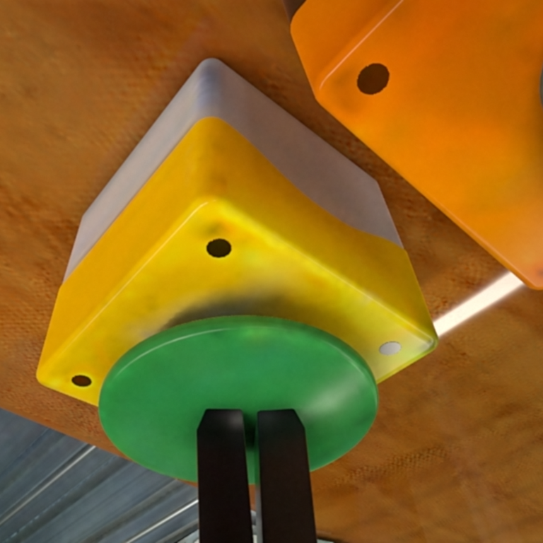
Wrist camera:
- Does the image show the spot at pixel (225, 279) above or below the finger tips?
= Above
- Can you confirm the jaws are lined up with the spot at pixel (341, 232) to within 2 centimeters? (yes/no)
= No
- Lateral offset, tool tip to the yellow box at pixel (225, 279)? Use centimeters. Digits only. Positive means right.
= -0.4
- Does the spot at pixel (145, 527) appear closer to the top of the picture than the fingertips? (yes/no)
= No
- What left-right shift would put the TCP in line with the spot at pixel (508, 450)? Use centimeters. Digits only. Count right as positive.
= +14.6
